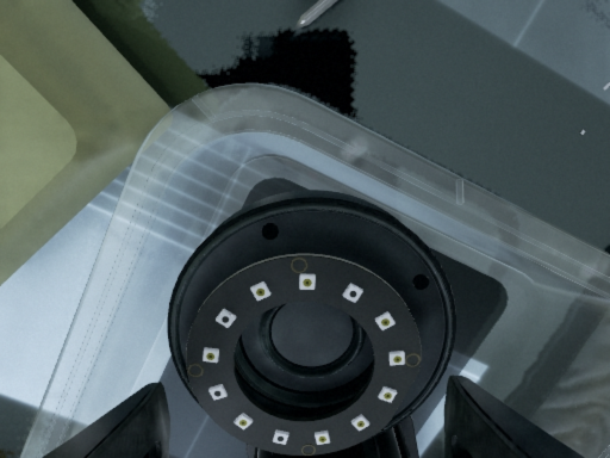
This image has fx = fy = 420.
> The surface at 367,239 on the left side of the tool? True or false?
false
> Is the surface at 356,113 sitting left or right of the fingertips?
right
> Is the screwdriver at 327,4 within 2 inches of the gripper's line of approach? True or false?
false
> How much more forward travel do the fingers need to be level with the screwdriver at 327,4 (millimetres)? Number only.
37
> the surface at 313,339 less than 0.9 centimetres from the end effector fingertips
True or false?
false
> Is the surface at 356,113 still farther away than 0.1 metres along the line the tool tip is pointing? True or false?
false
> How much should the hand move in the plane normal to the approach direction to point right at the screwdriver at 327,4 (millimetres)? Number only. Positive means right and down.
[6, -84]
